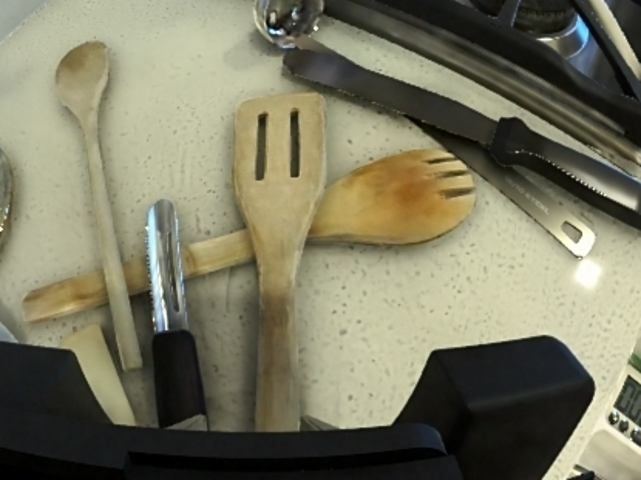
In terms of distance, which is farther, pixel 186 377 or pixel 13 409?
pixel 186 377

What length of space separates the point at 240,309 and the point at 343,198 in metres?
0.086

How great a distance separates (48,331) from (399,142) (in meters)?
0.258

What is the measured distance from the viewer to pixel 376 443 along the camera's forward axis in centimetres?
3.6

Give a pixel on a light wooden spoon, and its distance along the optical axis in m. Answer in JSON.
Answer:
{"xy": [87, 64], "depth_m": 0.325}

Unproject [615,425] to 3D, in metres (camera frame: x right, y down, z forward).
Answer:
(0.269, 0.169, 0.315)

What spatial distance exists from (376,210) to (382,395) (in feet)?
0.338

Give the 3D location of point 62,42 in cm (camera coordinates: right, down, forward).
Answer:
(-25.3, -19.5, 35.2)

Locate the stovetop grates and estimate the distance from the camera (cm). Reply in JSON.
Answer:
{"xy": [635, 102], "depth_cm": 22.9}

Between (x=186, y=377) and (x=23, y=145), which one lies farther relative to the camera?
(x=23, y=145)

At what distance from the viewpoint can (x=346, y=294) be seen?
0.797 ft

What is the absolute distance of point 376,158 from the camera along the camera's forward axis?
0.275 m

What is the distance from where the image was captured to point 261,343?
0.703 ft

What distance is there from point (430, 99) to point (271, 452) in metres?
0.277

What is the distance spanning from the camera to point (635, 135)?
23.9cm

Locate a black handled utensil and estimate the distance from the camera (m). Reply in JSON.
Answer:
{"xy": [173, 383], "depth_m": 0.204}

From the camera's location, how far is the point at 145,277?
0.239m

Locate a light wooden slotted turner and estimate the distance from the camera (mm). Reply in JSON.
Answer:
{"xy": [272, 202], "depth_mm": 243}

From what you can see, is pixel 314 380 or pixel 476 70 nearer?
pixel 314 380

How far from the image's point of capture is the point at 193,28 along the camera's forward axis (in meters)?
0.338

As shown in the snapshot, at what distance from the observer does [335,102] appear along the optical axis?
29.4 centimetres
